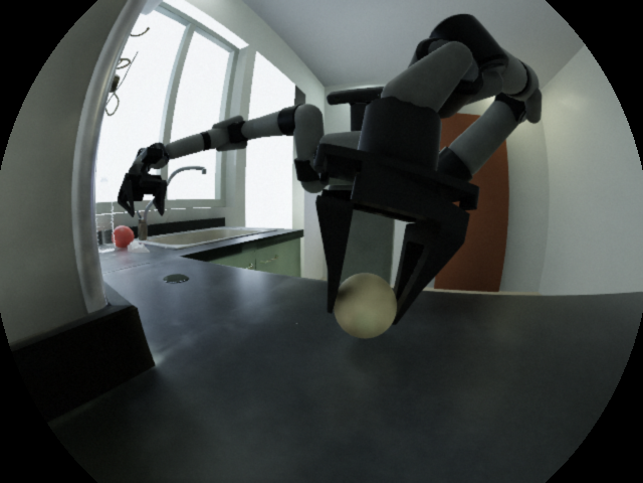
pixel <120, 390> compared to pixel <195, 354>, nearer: pixel <120, 390>
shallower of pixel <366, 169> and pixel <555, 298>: pixel <366, 169>
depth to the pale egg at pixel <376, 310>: 13 centimetres
